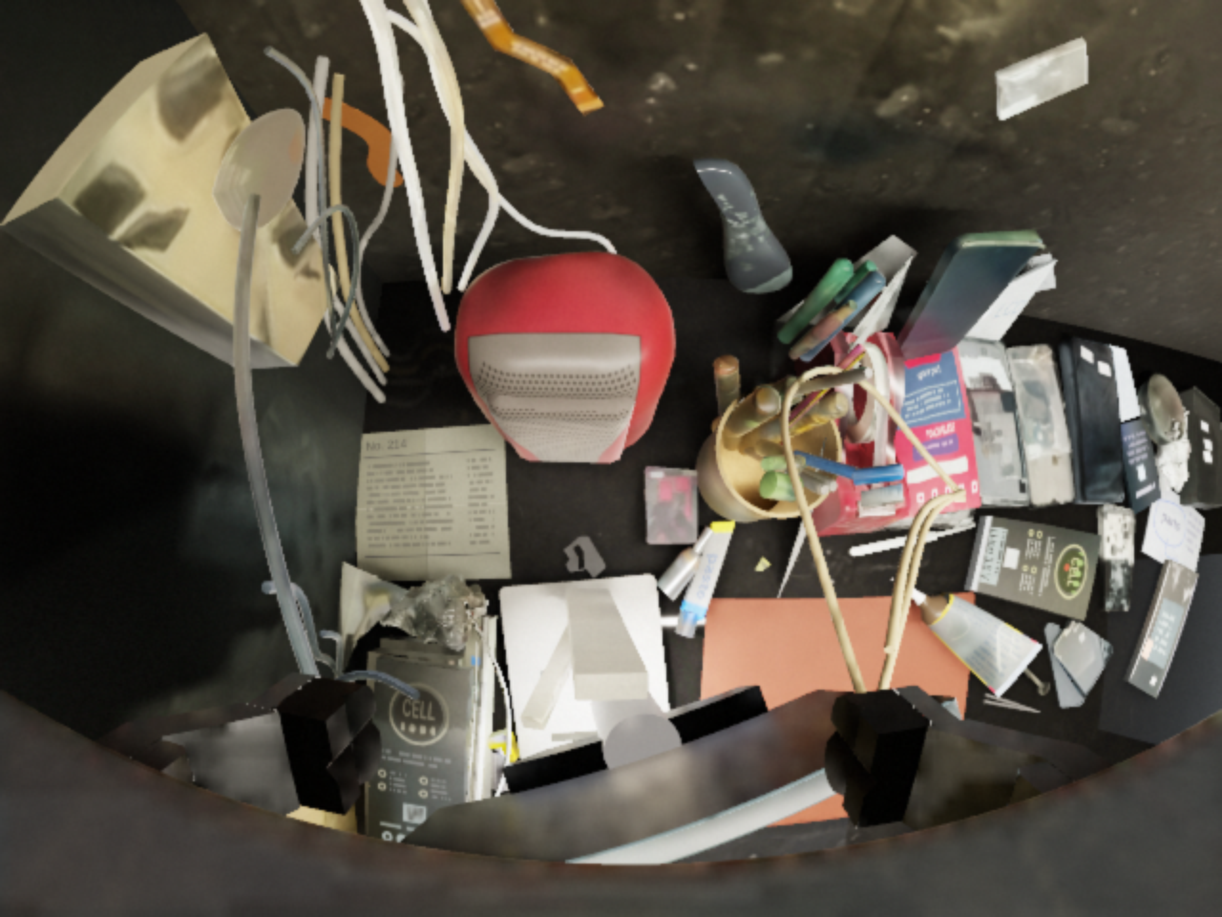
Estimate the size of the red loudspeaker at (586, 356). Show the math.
True span ≈ 12.4 cm
Edges: (454, 356), (674, 356)
Span in pixels = 674 - 454 = 220 px
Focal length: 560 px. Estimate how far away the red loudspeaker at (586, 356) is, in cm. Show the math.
Depth = focal length · true span / span in pixels = 560 · 12.4 / 220 = 31.6 cm
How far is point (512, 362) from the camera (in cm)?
28.9
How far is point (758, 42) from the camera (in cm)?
22.0
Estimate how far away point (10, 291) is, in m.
0.109
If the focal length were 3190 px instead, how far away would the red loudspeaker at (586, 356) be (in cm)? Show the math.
Depth = focal length · true span / span in pixels = 3190 · 12.4 / 220 = 179.8 cm
